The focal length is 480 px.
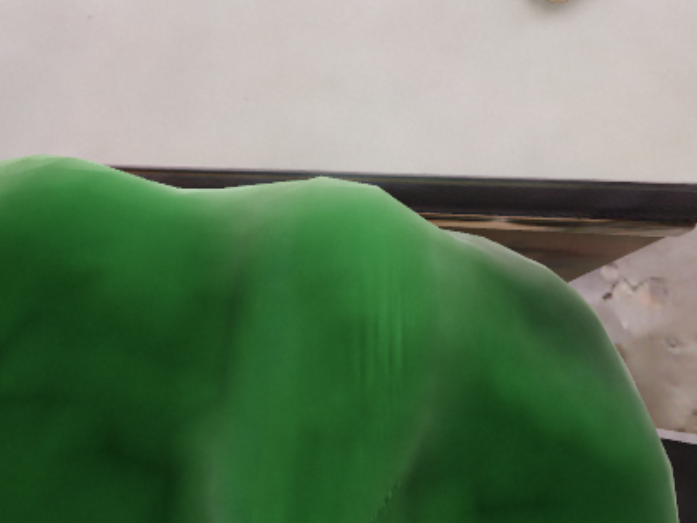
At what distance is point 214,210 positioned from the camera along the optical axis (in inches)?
3.78

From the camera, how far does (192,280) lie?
0.08 metres

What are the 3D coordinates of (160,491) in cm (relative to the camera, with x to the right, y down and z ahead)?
(-3.1, 3.8, 7.6)

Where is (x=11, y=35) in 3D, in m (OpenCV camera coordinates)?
(-0.380, -0.253, 0.516)

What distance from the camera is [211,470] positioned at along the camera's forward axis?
0.07m

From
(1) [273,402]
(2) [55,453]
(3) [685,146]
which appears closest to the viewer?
(1) [273,402]

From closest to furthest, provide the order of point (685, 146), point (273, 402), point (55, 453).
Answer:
point (273, 402) → point (55, 453) → point (685, 146)

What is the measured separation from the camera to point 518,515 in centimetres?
7.4

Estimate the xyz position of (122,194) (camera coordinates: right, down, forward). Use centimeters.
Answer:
(-4.5, -1.3, 9.1)

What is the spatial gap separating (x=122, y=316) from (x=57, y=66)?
56.2 cm

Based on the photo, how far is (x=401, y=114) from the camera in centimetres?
49.0

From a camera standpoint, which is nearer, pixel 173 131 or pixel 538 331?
pixel 538 331

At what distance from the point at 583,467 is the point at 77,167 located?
109 mm

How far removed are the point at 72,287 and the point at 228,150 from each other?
16.88 inches

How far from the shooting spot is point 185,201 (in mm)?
98

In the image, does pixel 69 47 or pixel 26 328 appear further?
pixel 69 47

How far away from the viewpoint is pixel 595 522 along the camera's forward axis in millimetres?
76

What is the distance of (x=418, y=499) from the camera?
0.07 meters

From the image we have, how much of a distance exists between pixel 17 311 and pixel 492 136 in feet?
1.55

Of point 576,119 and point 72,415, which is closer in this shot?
point 72,415

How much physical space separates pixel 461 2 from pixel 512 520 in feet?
1.80

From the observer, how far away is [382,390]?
0.05 metres
